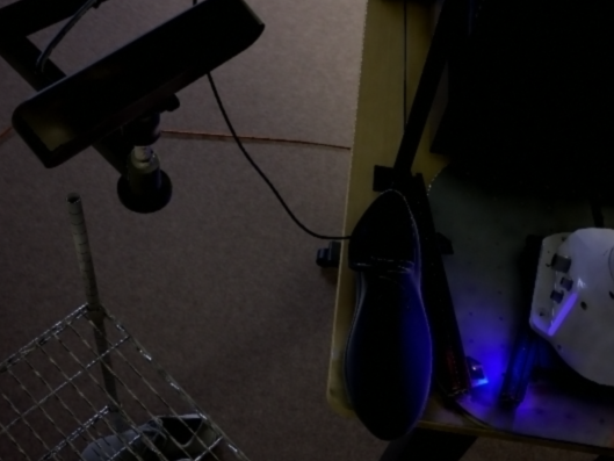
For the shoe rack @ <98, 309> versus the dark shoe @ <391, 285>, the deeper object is the shoe rack.
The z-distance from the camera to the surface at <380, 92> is 124.4 cm.
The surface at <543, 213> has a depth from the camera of 113.0 cm.
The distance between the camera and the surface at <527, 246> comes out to 106.2 cm.
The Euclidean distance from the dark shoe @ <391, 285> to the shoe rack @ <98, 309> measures 63.3 cm.
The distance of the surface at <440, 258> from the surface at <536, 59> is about 36.4 cm.
